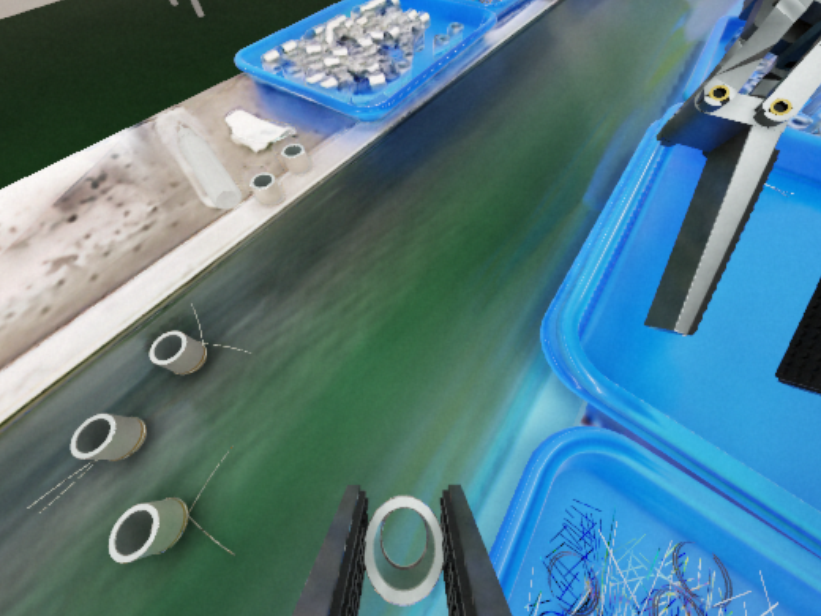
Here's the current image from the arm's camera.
object width the off-white cylinder near column 403, row 580 (millimeters): 23
camera-to-blue tray near column 583, row 469 distance (millimeters): 192
proximity winner the squeeze bottle near column 210, row 180 vs the white rag near column 250, row 125: squeeze bottle
